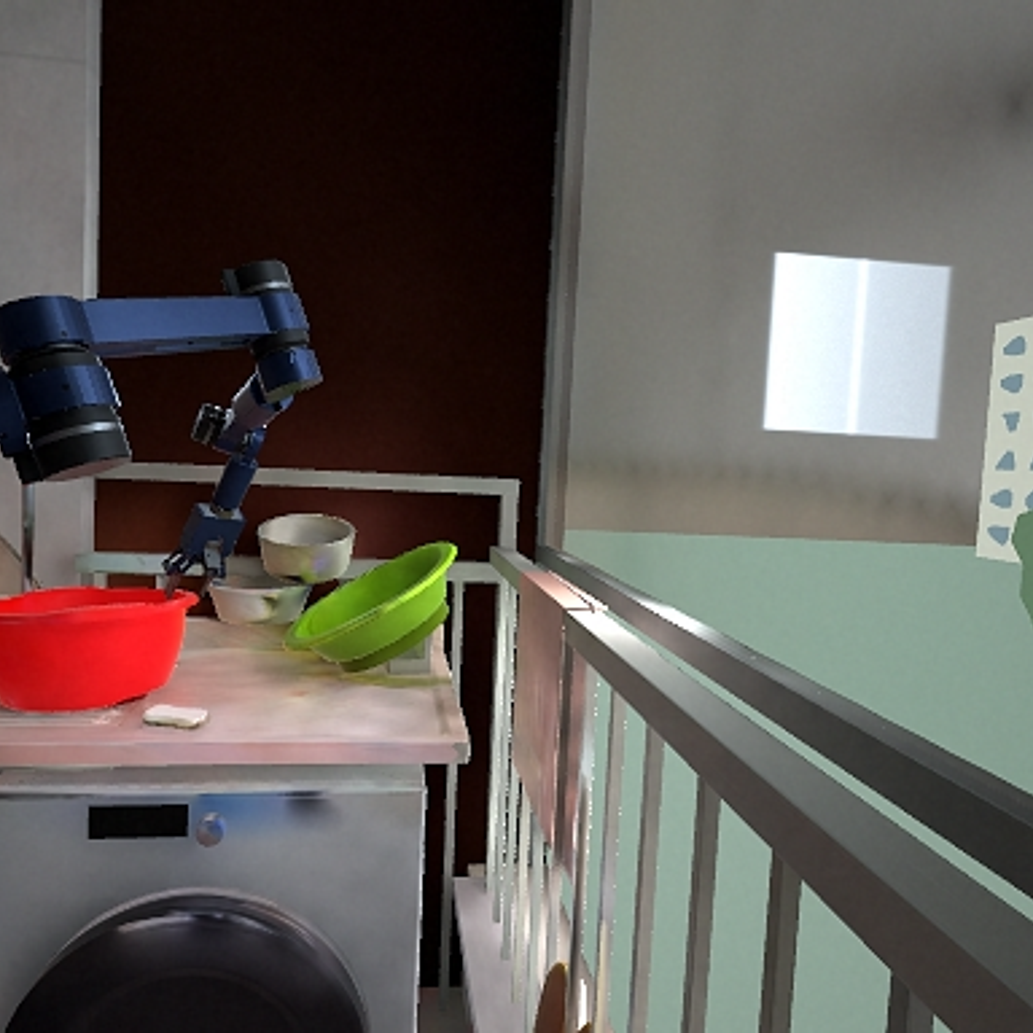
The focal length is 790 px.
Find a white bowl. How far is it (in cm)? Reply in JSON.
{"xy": [291, 539], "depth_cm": 176.8}
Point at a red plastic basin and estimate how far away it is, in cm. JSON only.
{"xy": [95, 630], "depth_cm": 119.8}
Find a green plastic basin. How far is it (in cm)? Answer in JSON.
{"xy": [361, 622], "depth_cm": 134.4}
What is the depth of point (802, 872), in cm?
45.0
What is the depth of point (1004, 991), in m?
0.30
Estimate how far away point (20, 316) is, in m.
0.75
